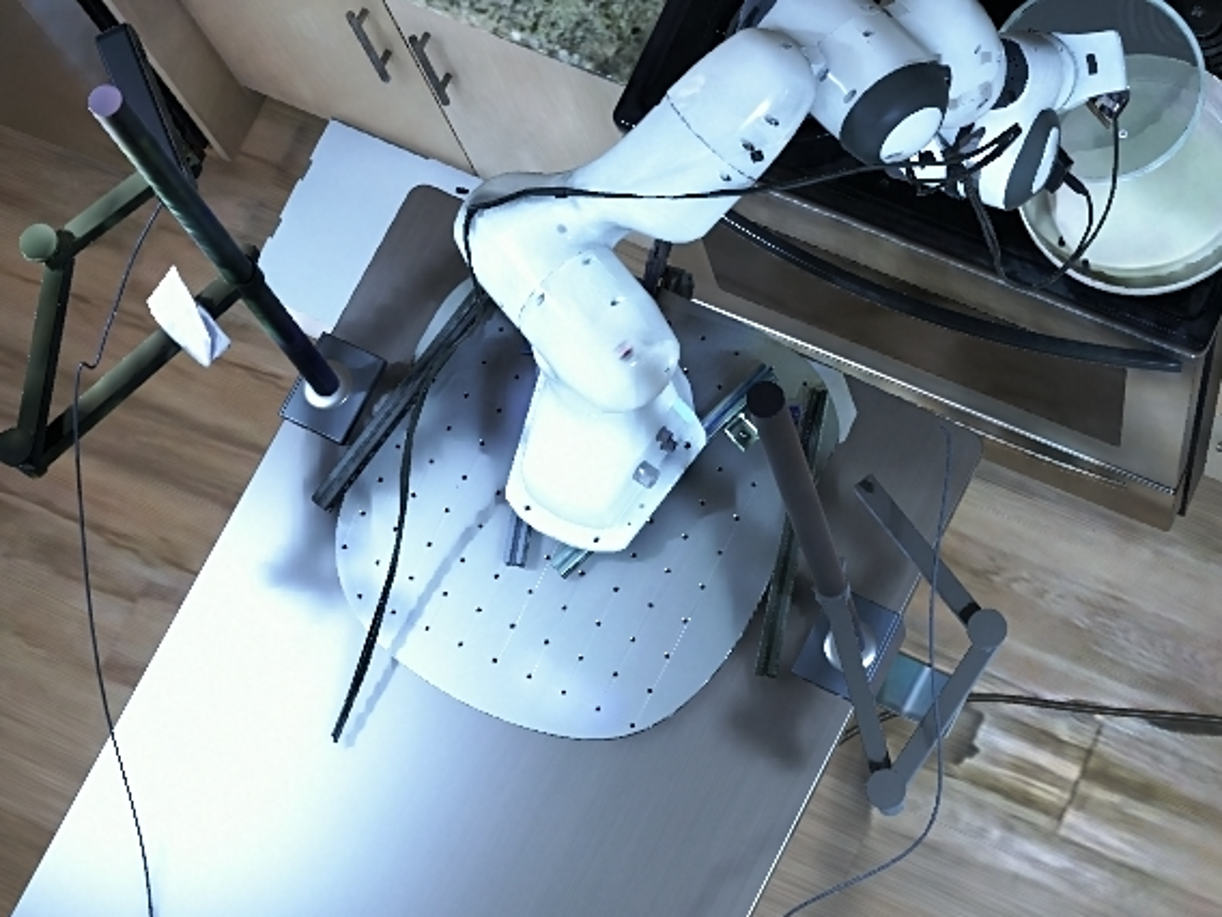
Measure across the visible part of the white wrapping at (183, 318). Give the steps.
Real span ≈ 8.8 cm
Opposite edges: (159, 285), (214, 359)
Span in pixels = √((214 − 159)² + (359 − 285)²) = 92 px
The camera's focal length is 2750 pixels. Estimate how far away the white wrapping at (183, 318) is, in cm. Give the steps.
Depth = focal length × real span ÷ span in pixels = 2750 × 8.8 ÷ 92 = 263.0 cm
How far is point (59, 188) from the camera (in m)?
4.29
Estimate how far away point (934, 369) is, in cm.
365.6
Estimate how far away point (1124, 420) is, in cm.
351.7
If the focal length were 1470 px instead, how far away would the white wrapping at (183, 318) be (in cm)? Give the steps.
Depth = focal length × real span ÷ span in pixels = 1470 × 8.8 ÷ 92 = 140.6 cm
